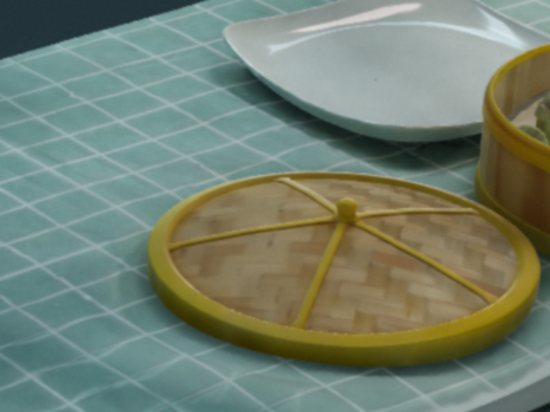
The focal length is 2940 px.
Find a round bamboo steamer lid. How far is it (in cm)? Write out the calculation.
Pixel: (236, 278)
Edges: (147, 252), (538, 285)
Apparent size = sqrt((538 - 147)^2 + (285 - 252)^2) = 392 px
Real size ≈ 25.5 cm
Distance from the camera = focal length * real size / apparent size = 2940 * 25.5 / 392 = 191.2 cm
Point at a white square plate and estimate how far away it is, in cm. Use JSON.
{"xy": [365, 74], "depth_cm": 223.1}
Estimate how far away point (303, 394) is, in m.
1.794
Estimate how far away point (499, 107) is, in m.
2.093
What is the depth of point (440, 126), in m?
2.104
